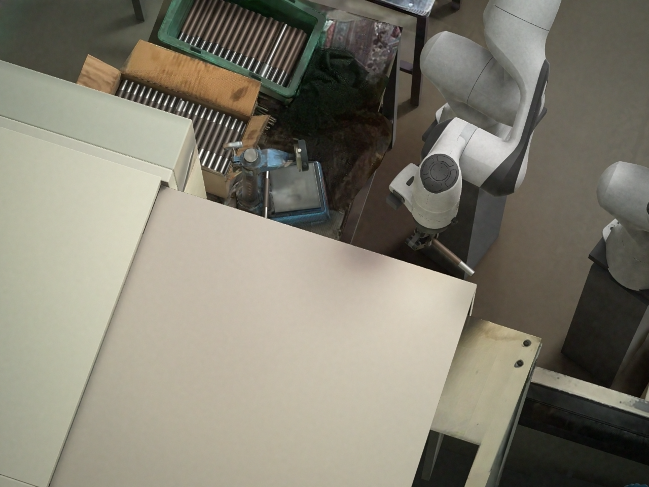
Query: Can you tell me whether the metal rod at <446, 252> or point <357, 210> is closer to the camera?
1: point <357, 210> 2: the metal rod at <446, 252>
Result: 2
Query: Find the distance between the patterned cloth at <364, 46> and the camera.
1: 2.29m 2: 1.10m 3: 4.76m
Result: 3
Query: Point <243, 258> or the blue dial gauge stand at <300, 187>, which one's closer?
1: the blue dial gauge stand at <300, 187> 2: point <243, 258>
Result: 2
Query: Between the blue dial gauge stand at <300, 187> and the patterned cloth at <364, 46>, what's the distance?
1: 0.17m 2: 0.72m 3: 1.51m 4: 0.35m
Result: 4
